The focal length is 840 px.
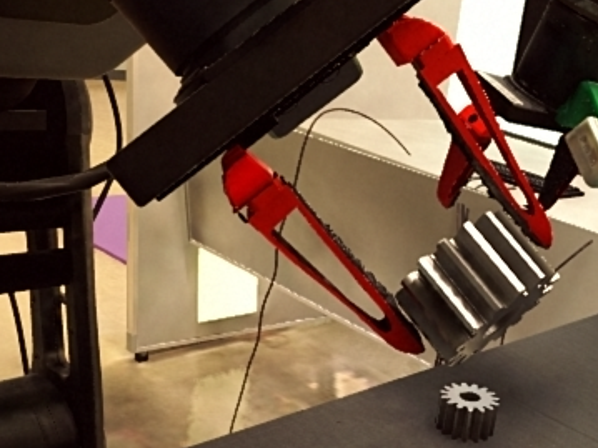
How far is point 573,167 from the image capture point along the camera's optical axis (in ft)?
2.04

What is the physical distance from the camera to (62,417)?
0.80 m

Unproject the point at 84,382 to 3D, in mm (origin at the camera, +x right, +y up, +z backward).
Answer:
(-182, -142, -793)

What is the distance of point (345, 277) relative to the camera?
201.3cm

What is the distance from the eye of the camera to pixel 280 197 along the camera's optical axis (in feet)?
0.75

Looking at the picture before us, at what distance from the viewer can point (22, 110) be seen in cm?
72.8

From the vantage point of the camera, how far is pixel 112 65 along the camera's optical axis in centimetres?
68.8

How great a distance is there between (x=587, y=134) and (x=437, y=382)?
0.23 meters

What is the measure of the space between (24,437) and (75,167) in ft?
0.77

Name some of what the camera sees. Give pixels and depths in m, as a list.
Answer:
- metallic planetary gear (457,322): 0.231 m

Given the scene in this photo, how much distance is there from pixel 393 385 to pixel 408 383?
1.3 cm

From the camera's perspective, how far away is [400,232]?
1.84m

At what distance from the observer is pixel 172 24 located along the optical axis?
0.709 feet

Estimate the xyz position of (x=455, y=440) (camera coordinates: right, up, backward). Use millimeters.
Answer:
(106, -148, -557)
